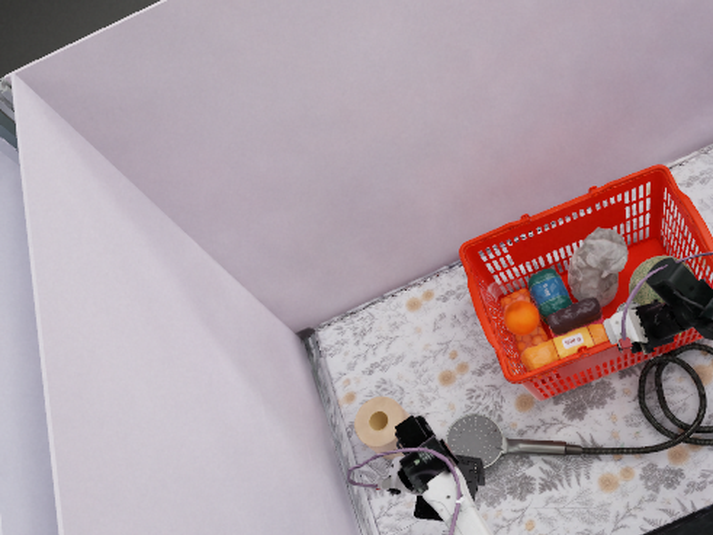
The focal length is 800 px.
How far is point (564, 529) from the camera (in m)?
1.565
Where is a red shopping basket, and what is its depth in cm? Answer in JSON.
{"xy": [568, 374], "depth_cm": 156.4}
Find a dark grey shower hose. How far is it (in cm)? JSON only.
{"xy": [693, 428], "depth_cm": 153.5}
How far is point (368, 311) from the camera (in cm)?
187.7
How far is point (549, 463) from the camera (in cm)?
162.7
